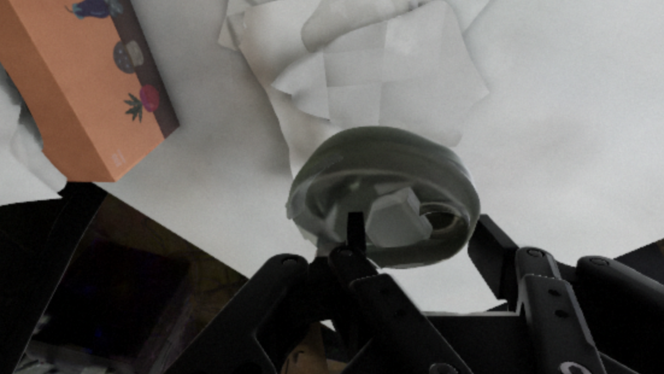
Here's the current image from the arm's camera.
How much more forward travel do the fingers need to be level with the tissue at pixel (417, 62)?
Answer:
0.186 m
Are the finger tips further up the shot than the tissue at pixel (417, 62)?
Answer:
no
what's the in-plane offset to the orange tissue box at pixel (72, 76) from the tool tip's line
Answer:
0.266 m to the left / 0.071 m up
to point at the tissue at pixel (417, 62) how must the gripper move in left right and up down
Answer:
0.031 m to the right / 0.084 m up
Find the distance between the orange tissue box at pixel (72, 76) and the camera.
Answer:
0.290 m
